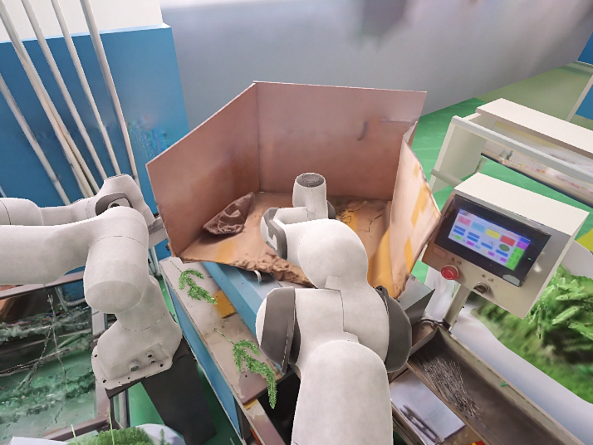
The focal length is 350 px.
In this image, is the off-white control panel at (488,215) over 2000 mm away from the camera?
Answer:
No
Please tell me the depth of the rag at (232,215) as seen from the camera. Tell me briefly.
Answer:
The distance between the lens and the rag at (232,215) is 1151 mm.
What is the distance between the camera and the long metal tray at (509,441)? Tell me briefly.
Answer:
The long metal tray at (509,441) is at a depth of 766 mm.
